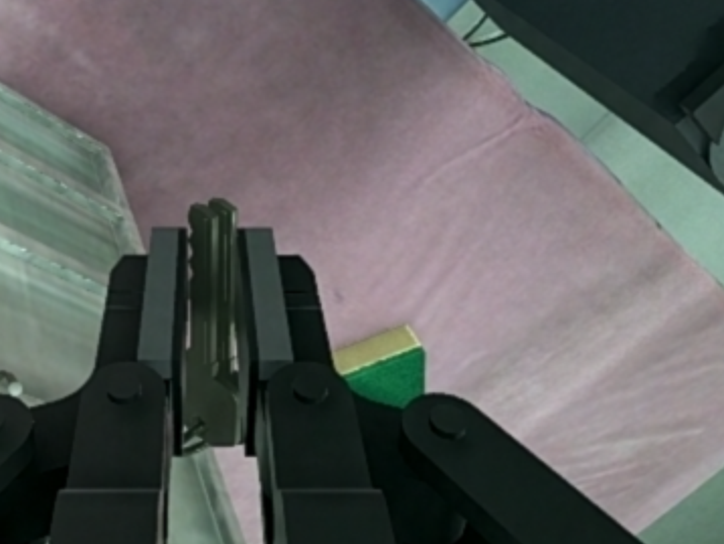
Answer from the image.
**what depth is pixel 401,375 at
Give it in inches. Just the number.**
23.3

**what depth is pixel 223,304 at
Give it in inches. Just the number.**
6.2

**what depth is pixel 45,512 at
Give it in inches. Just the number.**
4.3

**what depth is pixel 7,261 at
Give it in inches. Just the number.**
10.3

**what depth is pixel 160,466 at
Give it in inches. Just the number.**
4.1

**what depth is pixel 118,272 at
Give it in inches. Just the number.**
5.5

